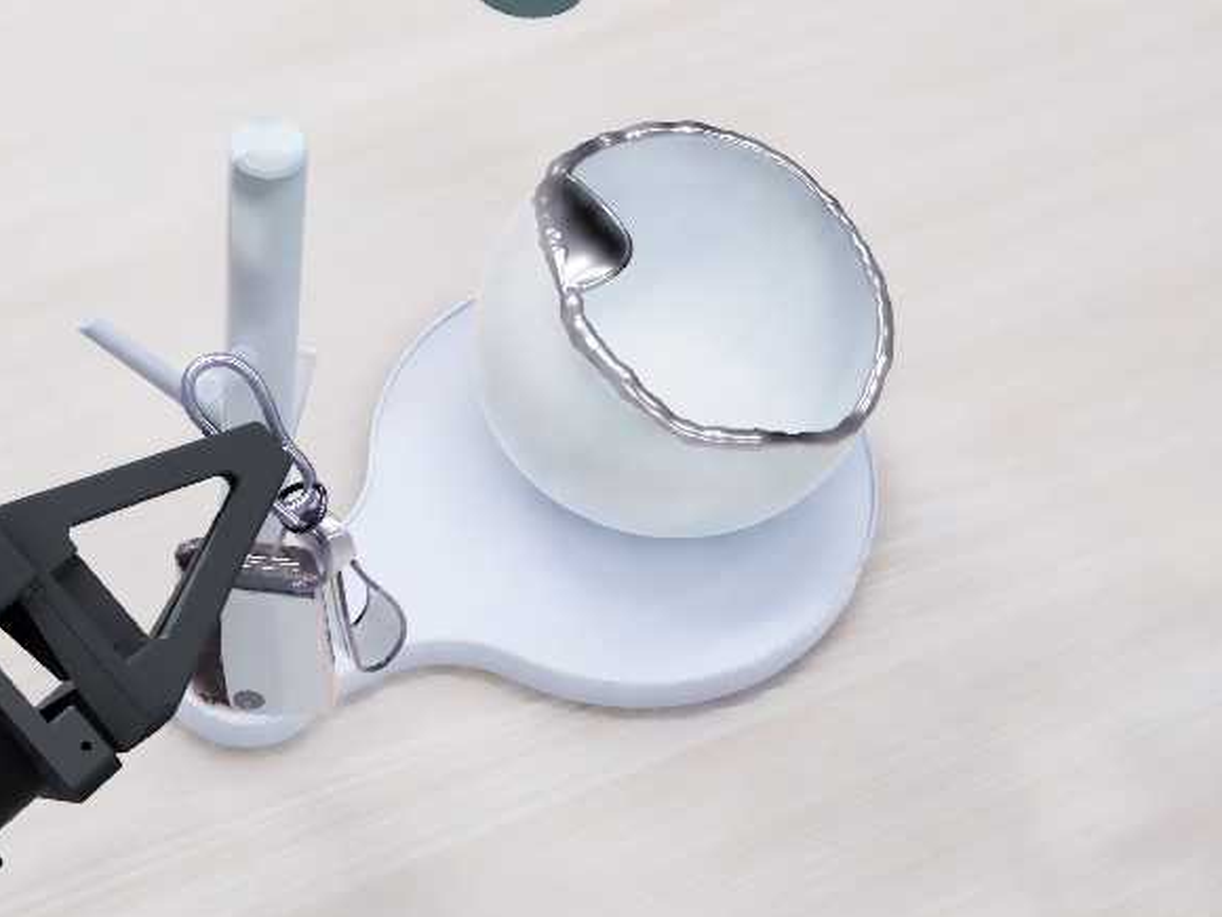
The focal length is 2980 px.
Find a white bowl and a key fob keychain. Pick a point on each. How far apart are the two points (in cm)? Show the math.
White bowl: pixel (654, 300), depth ≈ 100.7 cm
Key fob keychain: pixel (308, 610), depth ≈ 78.0 cm
Offset across the image ≈ 15.9 cm
Depth offset = 100.7 - 78.0 = 22.7 cm
Total distance = √(offset across the image² + depth offset²) = √(15.9² + 22.7²) = 27.7 cm
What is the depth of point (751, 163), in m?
0.97
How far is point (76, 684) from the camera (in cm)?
72.2
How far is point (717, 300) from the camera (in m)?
1.00
